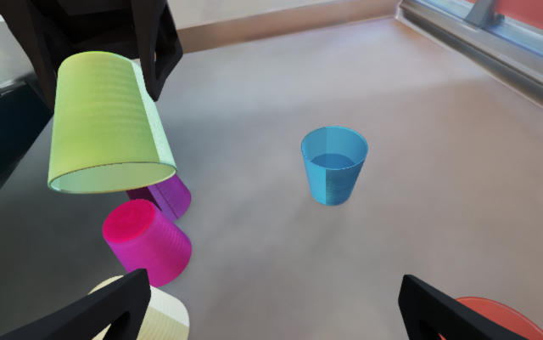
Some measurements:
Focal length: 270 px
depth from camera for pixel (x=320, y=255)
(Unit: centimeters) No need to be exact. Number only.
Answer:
31
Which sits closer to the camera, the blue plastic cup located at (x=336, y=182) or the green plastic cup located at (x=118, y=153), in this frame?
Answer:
green plastic cup
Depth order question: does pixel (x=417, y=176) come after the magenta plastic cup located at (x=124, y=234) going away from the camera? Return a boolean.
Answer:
true
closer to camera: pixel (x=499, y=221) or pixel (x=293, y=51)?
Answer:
pixel (x=499, y=221)
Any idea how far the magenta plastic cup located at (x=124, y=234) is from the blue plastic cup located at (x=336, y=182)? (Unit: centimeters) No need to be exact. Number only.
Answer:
22
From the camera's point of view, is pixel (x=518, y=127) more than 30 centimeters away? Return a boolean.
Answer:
true
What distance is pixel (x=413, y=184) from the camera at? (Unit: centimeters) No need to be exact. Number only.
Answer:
36
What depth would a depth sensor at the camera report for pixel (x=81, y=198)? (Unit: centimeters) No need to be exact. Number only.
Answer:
41
